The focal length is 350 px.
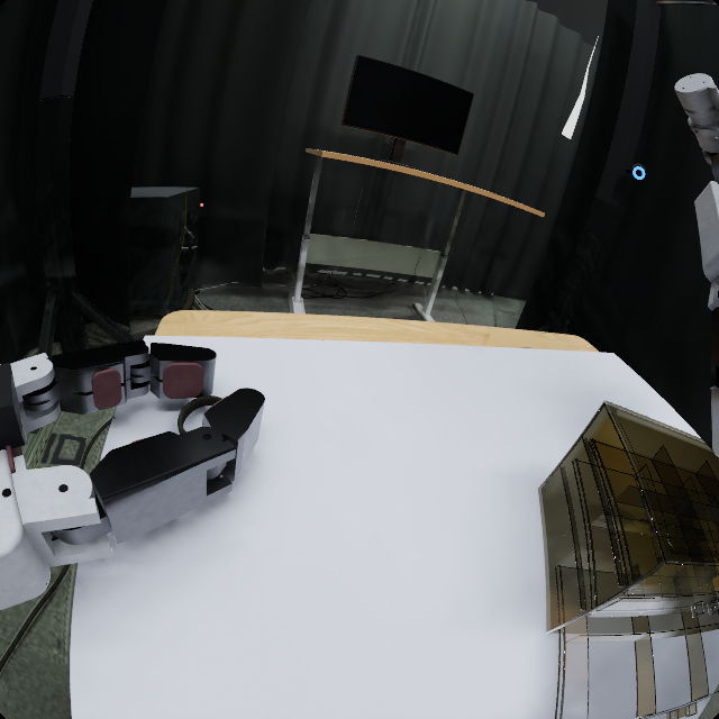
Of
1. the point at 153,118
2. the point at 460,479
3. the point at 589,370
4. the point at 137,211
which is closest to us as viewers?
the point at 460,479

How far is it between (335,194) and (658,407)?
1932 mm

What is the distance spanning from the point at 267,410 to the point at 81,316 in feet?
3.60

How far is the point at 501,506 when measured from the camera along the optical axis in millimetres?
237

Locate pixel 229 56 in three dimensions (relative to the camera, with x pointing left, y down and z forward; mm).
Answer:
(591, -1379, 1077)

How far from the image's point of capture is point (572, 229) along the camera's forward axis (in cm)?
133.0

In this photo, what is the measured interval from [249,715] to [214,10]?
2036 mm

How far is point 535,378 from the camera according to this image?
1.370 ft

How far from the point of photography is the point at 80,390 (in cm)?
17.6

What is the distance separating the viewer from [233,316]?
42.4 centimetres

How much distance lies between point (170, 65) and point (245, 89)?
1.333ft

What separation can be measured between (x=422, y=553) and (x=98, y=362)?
0.25 meters

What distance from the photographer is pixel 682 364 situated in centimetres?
100.5

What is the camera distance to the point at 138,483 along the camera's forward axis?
0.12 meters

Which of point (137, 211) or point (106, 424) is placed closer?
point (106, 424)

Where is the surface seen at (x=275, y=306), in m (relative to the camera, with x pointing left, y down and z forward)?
(0.416, -0.265, 1.680)

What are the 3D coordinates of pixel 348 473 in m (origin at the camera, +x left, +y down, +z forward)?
(0.008, 0.082, 0.241)

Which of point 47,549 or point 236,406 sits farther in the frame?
point 236,406

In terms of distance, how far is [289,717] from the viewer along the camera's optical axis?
99 millimetres

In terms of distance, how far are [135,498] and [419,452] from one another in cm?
21.1

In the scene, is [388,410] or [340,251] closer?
[388,410]

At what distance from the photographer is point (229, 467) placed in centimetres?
18.5

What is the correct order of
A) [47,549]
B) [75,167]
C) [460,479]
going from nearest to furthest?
[47,549] < [460,479] < [75,167]
